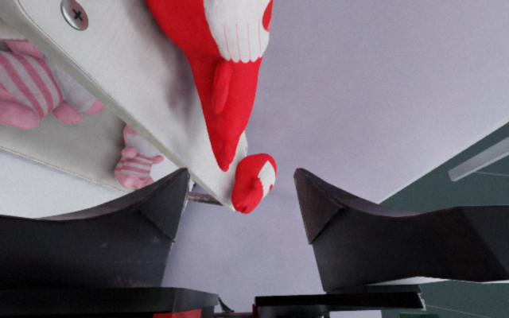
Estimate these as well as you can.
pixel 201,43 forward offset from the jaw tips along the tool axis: 7.2 centimeters
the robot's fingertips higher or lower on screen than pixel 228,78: lower
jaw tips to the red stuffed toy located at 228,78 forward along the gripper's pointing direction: 6.5 centimeters
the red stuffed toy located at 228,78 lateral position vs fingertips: 1.1 centimeters left
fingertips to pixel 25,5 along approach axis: 1.7 centimeters
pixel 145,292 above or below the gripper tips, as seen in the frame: below
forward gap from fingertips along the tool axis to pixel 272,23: 31.3 centimeters
